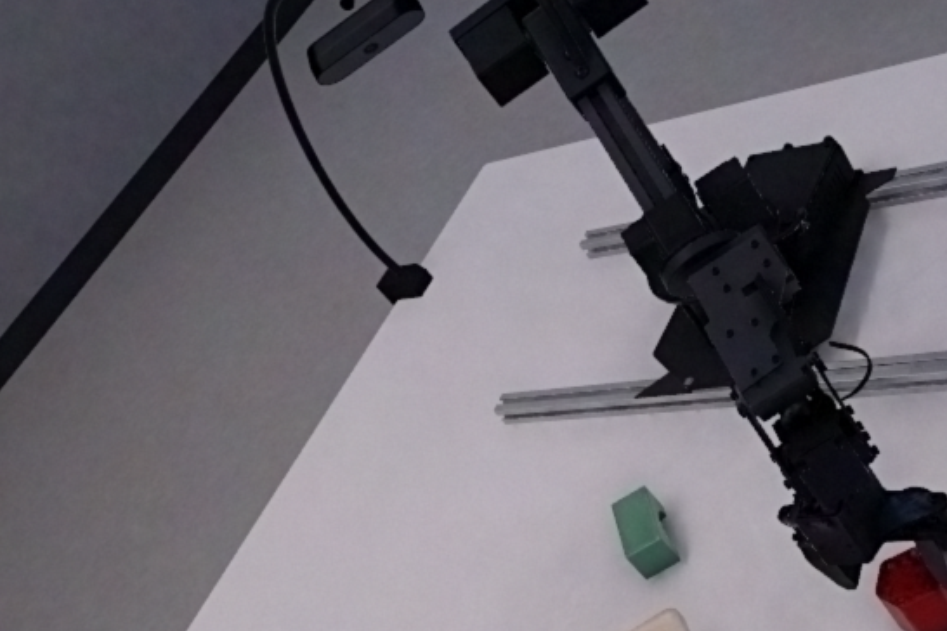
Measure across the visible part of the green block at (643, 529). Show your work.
True size ≈ 6.6 cm
Opposite edges: (631, 492), (657, 573)
Size in the image = √((657 - 631)² + (573 - 492)²) = 85 px
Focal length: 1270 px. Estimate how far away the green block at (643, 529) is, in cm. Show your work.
Distance from the camera = focal length × true size / size in the image = 1270 × 6.6 / 85 = 98.6 cm
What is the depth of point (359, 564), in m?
1.127
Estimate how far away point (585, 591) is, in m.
0.950
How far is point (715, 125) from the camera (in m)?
1.285
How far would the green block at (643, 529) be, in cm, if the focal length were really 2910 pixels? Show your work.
Distance from the camera = focal length × true size / size in the image = 2910 × 6.6 / 85 = 226.0 cm
